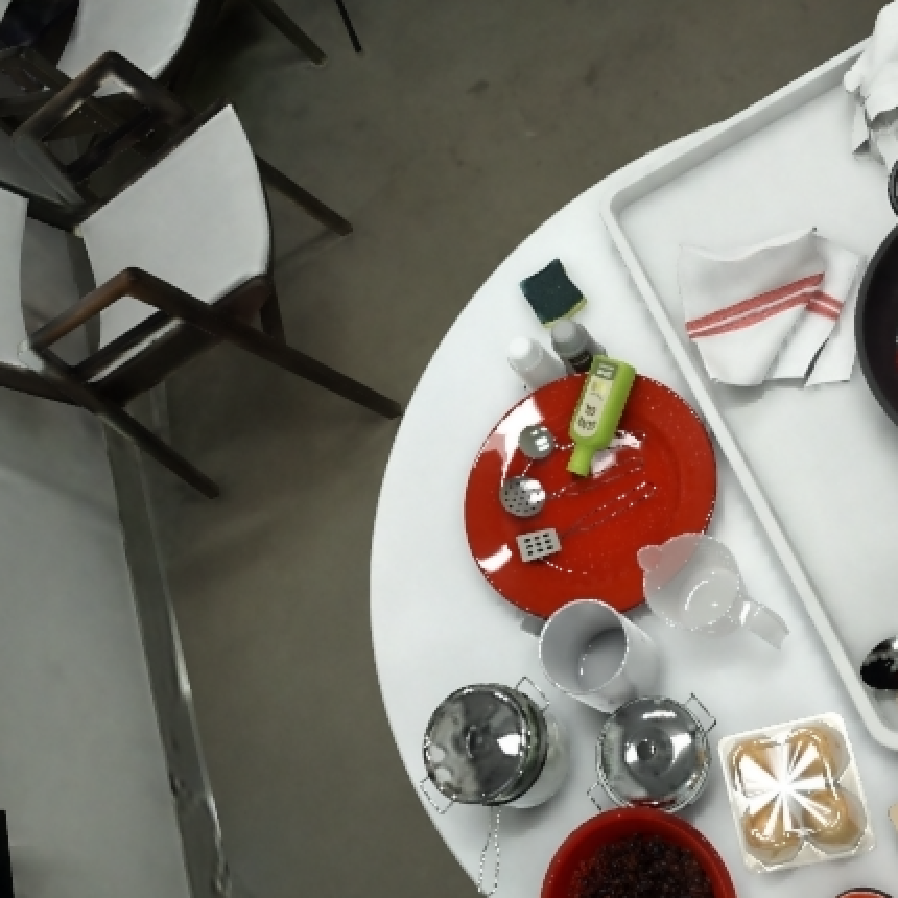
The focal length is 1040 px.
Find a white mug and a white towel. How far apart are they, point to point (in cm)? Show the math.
White mug: pixel (602, 648), depth ~ 95.7 cm
White towel: pixel (738, 337), depth ~ 99.7 cm
Difference in the image plane ~ 31.9 cm
Depth difference = 99.7 - 95.7 = 4.0 cm
Total distance = sqrt(difference in the image plane**2 + depth difference**2) = sqrt(31.9**2 + 4.0**2) = 32.1 cm
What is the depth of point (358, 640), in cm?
192.1
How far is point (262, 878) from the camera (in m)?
1.813
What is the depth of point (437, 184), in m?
2.276
